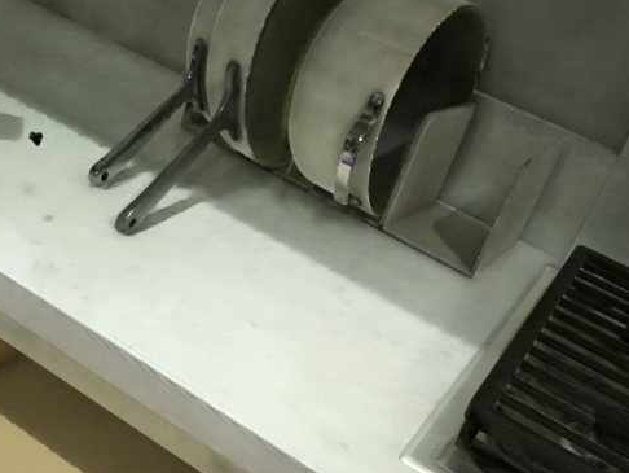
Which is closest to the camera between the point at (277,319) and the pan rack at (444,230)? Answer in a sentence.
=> When the point at (277,319) and the pan rack at (444,230) are compared by distance to the camera, the closer is the point at (277,319).
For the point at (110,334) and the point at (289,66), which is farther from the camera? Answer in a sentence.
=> Of the point at (110,334) and the point at (289,66), the more distant from the viewpoint is the point at (289,66).
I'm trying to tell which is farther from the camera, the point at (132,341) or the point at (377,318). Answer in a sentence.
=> Comparing how far the point at (132,341) and the point at (377,318) are from the camera, the farther is the point at (377,318).
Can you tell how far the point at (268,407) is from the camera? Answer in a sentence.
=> The depth at the point at (268,407) is 62.6 cm.
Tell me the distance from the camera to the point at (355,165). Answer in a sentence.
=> By my estimate, the point at (355,165) is 91.2 cm from the camera.
